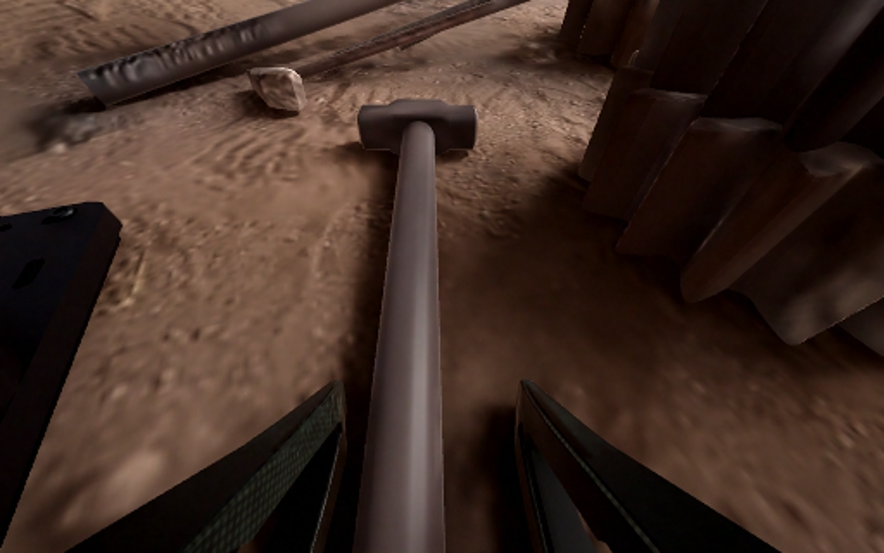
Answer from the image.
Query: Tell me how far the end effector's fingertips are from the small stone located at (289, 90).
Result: Something like 249 mm.
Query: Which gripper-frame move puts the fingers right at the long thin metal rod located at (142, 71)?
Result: The long thin metal rod located at (142, 71) is 212 mm to the left, 121 mm up and 199 mm forward.
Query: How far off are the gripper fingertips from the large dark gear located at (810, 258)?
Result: Roughly 142 mm.
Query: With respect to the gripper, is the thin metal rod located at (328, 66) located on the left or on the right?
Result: Should be left.
